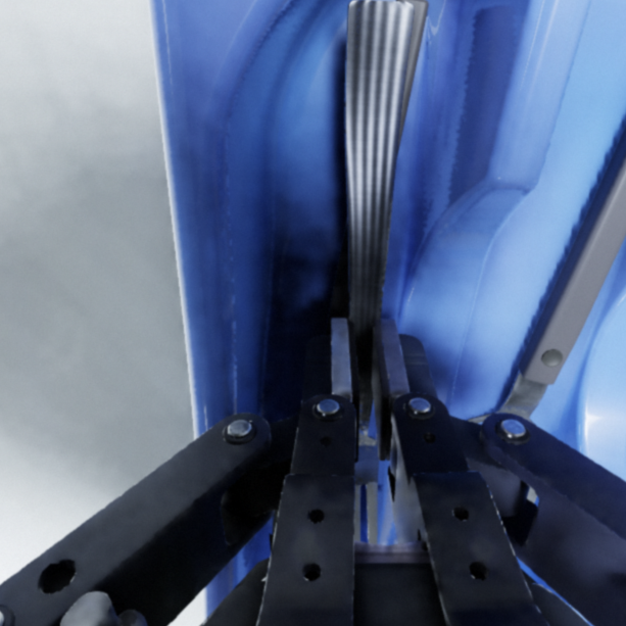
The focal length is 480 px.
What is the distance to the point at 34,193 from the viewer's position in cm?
15.2

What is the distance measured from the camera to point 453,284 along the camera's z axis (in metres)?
0.150

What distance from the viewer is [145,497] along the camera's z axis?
8.8 cm

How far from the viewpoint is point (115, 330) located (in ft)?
0.580

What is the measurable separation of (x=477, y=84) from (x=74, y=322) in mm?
150

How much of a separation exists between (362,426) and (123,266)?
9.6cm

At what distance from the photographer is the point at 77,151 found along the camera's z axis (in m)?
0.145

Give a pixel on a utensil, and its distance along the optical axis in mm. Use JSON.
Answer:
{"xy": [605, 218], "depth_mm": 134}

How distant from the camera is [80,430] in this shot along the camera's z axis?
202mm

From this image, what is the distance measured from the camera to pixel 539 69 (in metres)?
0.086

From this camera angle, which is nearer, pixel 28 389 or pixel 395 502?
pixel 395 502

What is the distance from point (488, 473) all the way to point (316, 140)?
0.325 ft

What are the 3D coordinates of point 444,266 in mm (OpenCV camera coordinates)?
(40, -14, 144)

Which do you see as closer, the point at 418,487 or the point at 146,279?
the point at 418,487

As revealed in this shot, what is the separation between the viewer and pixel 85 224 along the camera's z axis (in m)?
0.157

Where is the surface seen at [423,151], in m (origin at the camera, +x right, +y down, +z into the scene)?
(0.031, -0.046, 0.135)

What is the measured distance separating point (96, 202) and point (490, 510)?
13.9 cm

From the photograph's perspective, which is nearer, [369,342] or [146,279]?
[369,342]
